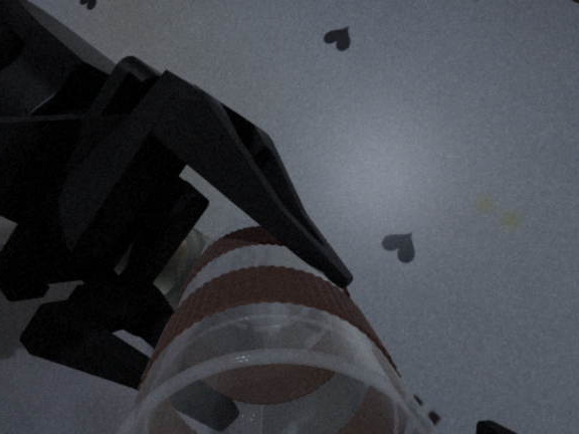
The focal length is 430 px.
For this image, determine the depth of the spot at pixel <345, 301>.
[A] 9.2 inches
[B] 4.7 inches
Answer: B
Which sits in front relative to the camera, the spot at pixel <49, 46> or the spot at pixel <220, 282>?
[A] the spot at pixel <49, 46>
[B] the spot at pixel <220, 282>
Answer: B
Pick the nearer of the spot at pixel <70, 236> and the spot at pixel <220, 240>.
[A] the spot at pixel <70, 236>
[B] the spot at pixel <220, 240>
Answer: A
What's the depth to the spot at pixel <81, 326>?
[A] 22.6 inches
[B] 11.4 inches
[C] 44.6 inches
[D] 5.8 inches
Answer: D
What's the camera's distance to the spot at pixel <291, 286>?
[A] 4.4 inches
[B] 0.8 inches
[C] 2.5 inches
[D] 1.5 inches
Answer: A
